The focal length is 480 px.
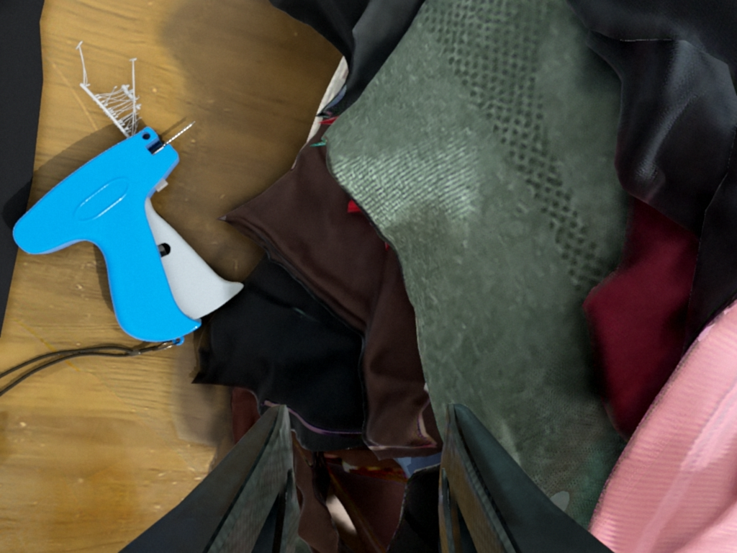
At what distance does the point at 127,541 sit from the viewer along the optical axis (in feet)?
1.11

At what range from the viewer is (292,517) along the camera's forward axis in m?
0.09

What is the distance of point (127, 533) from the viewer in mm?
339

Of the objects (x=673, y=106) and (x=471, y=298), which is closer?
(x=673, y=106)

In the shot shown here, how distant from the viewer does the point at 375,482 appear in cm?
32.8

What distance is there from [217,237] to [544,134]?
0.23 metres

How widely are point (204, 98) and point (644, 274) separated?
292 mm

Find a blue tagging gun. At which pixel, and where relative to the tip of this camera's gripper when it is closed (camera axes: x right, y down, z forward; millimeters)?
(110, 188), offset (-159, -86, 199)

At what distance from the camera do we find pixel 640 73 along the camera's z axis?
0.16 m

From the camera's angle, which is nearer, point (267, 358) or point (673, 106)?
point (673, 106)

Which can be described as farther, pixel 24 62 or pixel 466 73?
pixel 24 62

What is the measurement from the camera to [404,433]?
0.834ft

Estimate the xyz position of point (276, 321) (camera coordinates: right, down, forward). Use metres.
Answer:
(-0.063, 0.031, 0.329)

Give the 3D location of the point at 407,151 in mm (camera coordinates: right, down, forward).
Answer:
(17, -55, 213)

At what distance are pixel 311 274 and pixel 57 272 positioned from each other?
16.5cm

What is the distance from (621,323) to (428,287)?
0.255ft

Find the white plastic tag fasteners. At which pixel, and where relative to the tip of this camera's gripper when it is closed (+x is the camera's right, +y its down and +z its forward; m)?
(94, 97), offset (-0.164, -0.140, 0.191)

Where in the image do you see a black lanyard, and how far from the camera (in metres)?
[134,352], 0.327 metres

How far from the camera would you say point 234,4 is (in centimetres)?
33.3

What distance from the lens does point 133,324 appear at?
30.6cm
